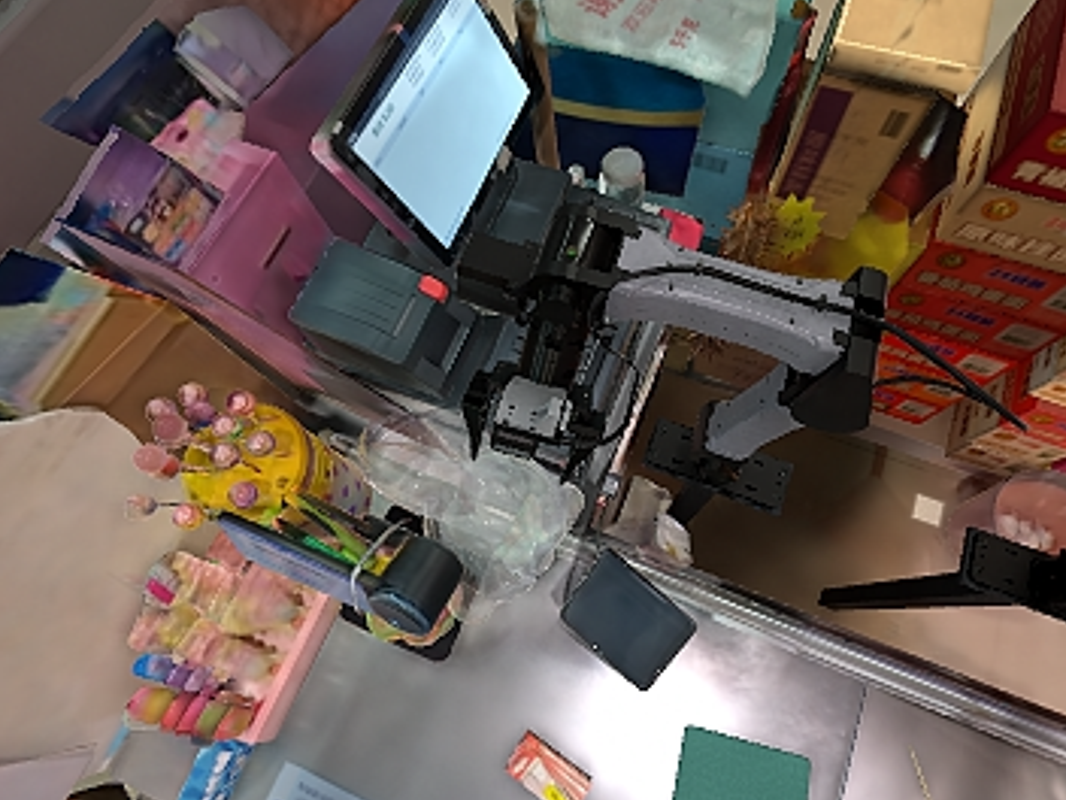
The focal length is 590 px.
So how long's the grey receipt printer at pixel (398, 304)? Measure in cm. 21.2cm
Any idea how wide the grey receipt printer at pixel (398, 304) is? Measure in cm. 14.4cm
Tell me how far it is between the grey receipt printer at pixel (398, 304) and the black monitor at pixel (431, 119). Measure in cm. 21.2cm
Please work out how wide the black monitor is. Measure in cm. 21.3cm
